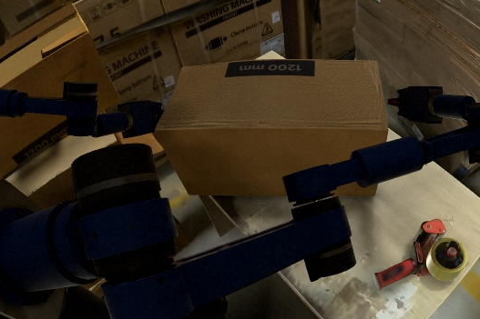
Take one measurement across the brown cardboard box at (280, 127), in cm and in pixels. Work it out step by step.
Real span ≈ 54.2 cm
Edge pixels: (155, 127), (388, 127)
Span in the image = 388 - 155 = 233 px
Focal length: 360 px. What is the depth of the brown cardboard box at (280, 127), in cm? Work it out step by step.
Depth = focal length * real span / span in the image = 360 * 54.2 / 233 = 83.7 cm
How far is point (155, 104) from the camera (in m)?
0.885
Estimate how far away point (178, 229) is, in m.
1.687
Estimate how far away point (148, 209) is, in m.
0.305
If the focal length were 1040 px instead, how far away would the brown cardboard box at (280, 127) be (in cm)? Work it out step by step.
Depth = focal length * real span / span in the image = 1040 * 54.2 / 233 = 241.9 cm
